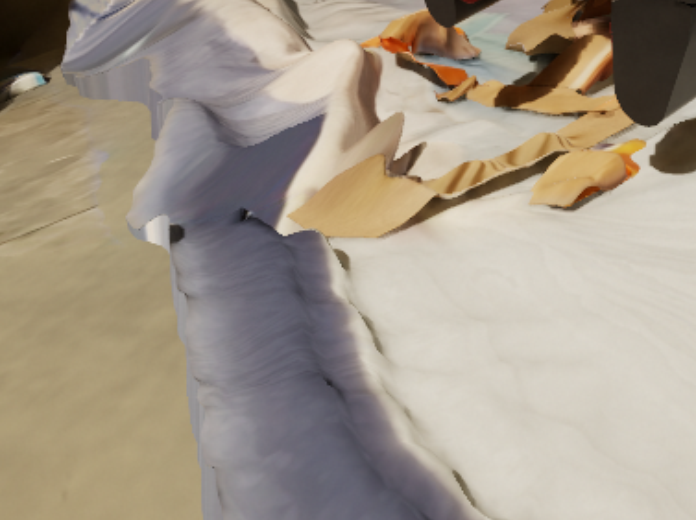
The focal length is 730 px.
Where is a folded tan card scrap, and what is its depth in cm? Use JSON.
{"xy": [617, 163], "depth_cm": 31.0}
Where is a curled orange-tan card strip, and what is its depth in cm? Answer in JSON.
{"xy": [420, 35], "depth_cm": 46.4}
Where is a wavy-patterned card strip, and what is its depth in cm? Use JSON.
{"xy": [373, 194], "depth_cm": 33.3}
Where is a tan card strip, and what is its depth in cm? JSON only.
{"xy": [479, 93], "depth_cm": 43.7}
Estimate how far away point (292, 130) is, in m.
0.36
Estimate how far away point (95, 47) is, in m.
0.76
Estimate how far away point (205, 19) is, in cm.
58.2
